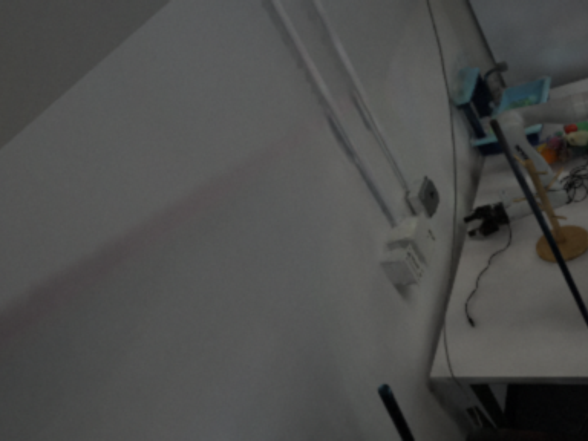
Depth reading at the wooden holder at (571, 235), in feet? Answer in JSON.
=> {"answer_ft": 6.5}
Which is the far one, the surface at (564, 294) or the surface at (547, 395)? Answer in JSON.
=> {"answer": "surface at (547, 395)"}
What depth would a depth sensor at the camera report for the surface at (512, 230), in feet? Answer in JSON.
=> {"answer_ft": 7.1}
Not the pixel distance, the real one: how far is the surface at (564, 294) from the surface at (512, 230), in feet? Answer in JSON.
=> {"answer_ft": 1.3}
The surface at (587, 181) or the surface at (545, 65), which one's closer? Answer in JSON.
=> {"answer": "surface at (587, 181)"}
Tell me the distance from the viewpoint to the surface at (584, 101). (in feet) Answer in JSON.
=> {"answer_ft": 6.2}
